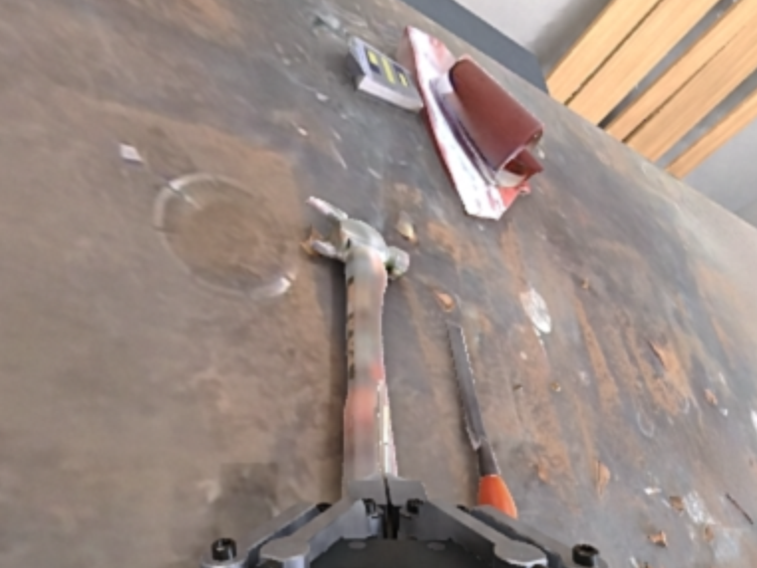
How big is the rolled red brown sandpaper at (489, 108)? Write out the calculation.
Actual span ≈ 14.3 cm
Edge pixels: (457, 59), (532, 174)
Span in pixels = √((532 − 457)² + (174 − 59)²) = 137 px
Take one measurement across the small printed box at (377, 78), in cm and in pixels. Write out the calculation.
Actual span ≈ 8.7 cm
Edge pixels: (346, 57), (420, 107)
Span in pixels = √((420 − 346)² + (107 − 57)²) = 89 px
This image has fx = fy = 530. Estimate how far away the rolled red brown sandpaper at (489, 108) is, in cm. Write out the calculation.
Distance = focal length × actual span ÷ span in pixels = 530 × 14.3 ÷ 137 = 55.3 cm
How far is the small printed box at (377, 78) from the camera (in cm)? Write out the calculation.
Distance = focal length × actual span ÷ span in pixels = 530 × 8.7 ÷ 89 = 51.8 cm
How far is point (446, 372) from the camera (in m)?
0.405
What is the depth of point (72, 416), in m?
0.253
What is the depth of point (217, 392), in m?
0.298
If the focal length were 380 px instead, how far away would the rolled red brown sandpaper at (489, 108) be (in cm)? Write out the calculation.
Distance = focal length × actual span ÷ span in pixels = 380 × 14.3 ÷ 137 = 39.7 cm
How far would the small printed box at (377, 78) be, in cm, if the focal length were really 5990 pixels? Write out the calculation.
Distance = focal length × actual span ÷ span in pixels = 5990 × 8.7 ÷ 89 = 585.5 cm
